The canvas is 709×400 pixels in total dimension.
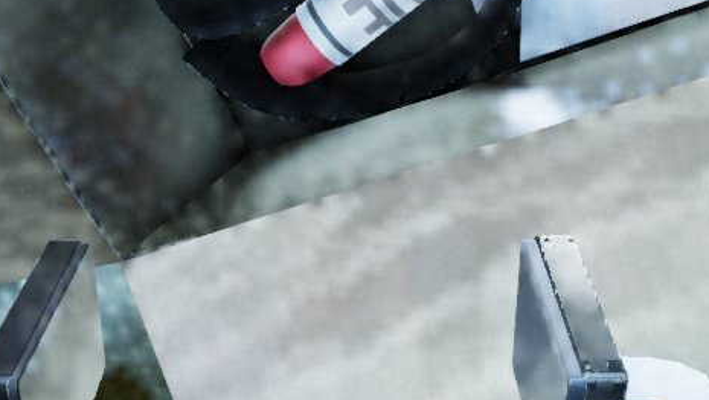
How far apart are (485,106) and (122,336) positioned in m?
0.77

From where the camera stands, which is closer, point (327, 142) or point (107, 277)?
point (327, 142)

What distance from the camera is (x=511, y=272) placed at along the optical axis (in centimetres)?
37.5

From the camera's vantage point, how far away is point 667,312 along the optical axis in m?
0.36

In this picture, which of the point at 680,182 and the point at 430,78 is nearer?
the point at 680,182

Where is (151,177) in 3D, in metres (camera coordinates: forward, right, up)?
(0.446, -0.086, 0.009)

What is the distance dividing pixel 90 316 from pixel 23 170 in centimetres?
25.3

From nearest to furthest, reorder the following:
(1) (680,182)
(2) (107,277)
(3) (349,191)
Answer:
(1) (680,182) < (3) (349,191) < (2) (107,277)

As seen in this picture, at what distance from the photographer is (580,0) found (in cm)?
46.8

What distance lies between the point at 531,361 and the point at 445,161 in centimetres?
23.7

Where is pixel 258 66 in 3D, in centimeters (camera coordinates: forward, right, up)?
(49.3, -4.5, 6.2)

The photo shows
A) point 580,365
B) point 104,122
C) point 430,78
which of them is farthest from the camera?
point 430,78

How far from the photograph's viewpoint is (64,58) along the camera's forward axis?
16.59 inches

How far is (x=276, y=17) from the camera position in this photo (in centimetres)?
50.4

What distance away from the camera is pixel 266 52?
1.590 feet

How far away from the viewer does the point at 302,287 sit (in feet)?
1.28

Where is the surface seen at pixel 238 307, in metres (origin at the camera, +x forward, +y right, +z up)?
(0.397, -0.043, -0.040)

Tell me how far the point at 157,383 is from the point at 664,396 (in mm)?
1085

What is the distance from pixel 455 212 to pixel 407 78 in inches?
4.20

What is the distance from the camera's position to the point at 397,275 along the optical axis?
383 millimetres

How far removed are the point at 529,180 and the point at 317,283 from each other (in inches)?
3.37

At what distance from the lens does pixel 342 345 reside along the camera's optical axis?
0.39 metres
